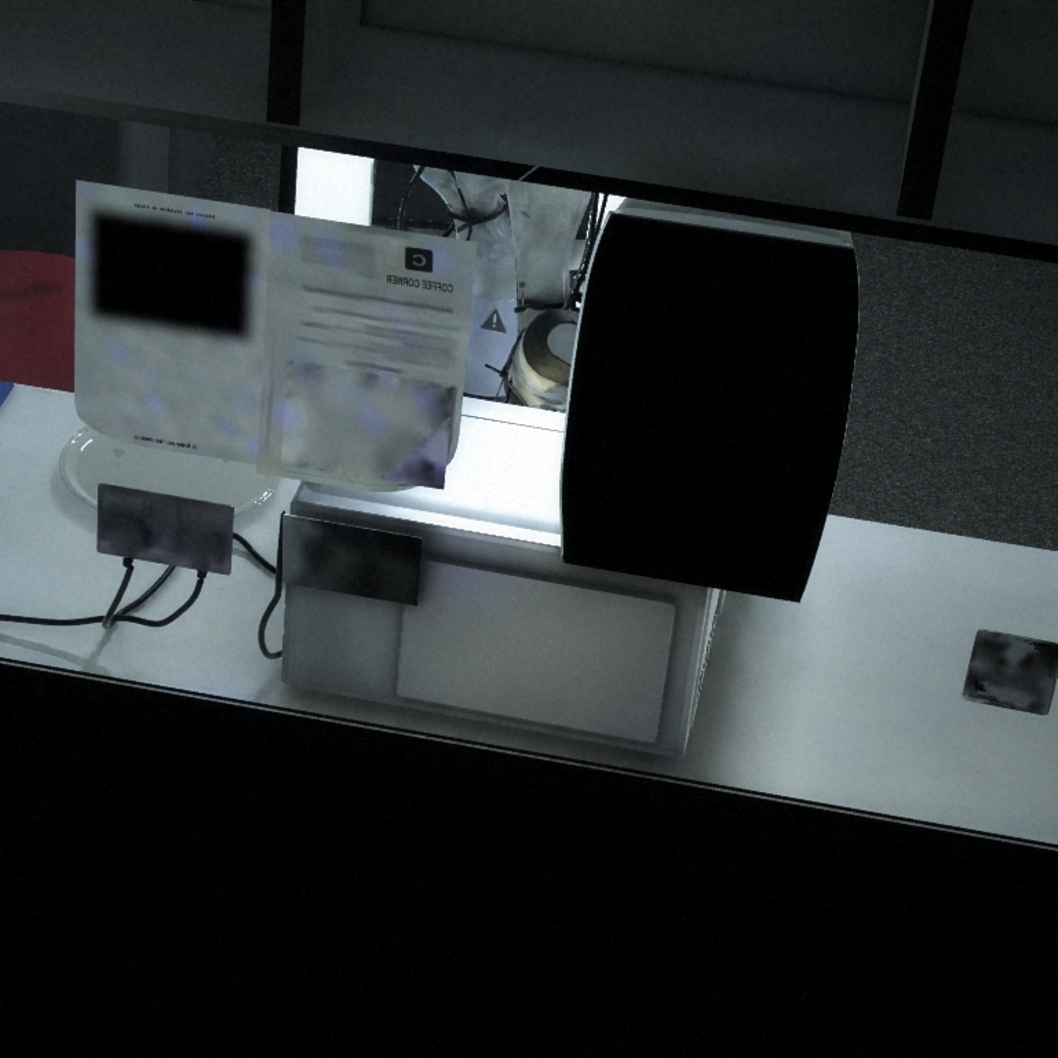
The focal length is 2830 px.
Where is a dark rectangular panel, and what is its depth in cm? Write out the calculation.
Location: (316, 554)
Endpoints: (282, 548), (419, 571)
Size in pixels = sqrt((419 - 282)^2 + (571 - 548)^2) = 139 px
Physical size ≈ 14.5 cm
Distance from the camera = focal length * physical size / size in pixels = 2830 * 14.5 / 139 = 295.2 cm
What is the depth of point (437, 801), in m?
3.044
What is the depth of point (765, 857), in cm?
298.9
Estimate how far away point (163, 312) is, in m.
2.795
